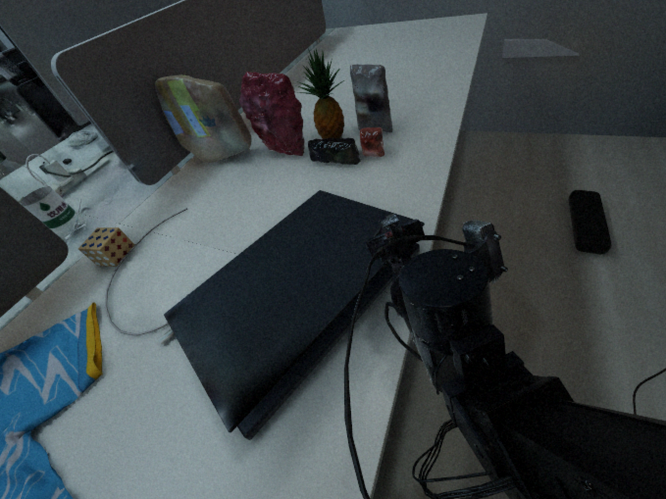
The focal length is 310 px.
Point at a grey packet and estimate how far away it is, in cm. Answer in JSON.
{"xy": [374, 103], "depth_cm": 74.8}
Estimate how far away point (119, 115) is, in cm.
70.9
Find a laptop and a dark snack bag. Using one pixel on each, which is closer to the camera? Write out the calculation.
Laptop: pixel (301, 312), depth ≈ 41.6 cm
Dark snack bag: pixel (347, 155), depth ≈ 71.6 cm
Comparison: 41.6 < 71.6
Answer: laptop
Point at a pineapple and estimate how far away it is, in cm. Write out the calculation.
Pixel: (328, 105)
Edge pixels: (320, 57), (320, 136)
Apparent span = 136 − 57 = 79 px
Physical span ≈ 17.9 cm
Depth = focal length × physical span / apparent span = 310 × 17.9 / 79 = 70.2 cm
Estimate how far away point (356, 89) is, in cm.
74.4
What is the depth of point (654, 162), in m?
1.545
